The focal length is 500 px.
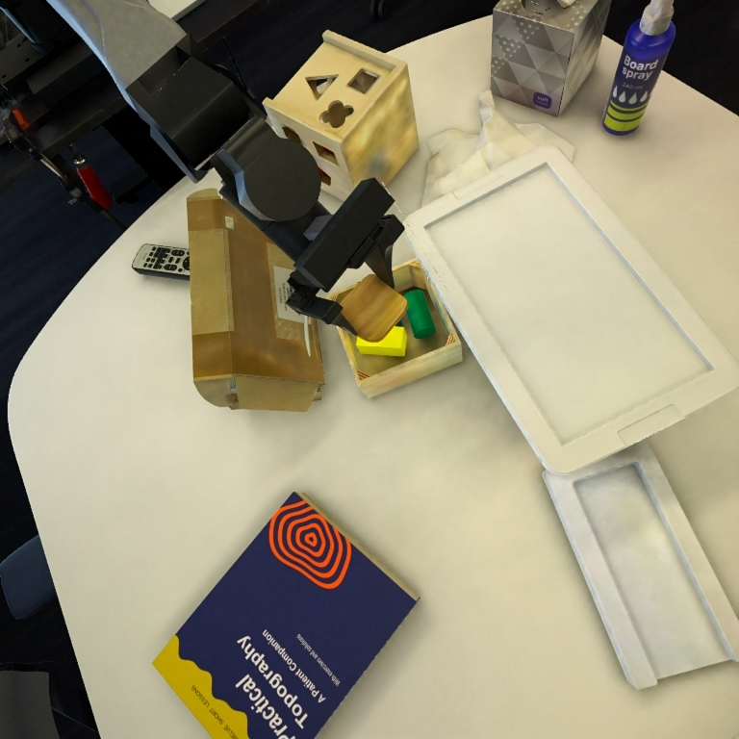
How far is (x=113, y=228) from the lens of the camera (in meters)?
1.86

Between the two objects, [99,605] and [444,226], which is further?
[99,605]

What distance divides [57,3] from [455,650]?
68.0cm

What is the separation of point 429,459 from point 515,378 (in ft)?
0.55

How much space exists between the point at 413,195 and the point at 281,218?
413mm

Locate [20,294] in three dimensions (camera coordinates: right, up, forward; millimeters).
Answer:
(-1287, 275, 1846)

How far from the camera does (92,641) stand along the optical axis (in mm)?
624

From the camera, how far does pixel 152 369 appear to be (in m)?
0.73

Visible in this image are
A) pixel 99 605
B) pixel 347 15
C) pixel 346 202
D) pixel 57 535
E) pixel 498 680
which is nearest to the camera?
pixel 346 202

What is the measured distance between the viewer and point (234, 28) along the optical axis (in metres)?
0.73

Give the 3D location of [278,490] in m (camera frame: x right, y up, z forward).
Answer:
(-0.116, -0.154, 0.637)

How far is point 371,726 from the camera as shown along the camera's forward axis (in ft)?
1.75

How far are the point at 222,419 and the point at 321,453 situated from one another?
0.15 metres

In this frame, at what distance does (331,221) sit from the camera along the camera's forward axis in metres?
0.40

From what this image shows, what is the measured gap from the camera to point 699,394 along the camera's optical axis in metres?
0.46

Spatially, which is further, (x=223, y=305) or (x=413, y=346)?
(x=413, y=346)

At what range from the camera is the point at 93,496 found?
68.7 cm
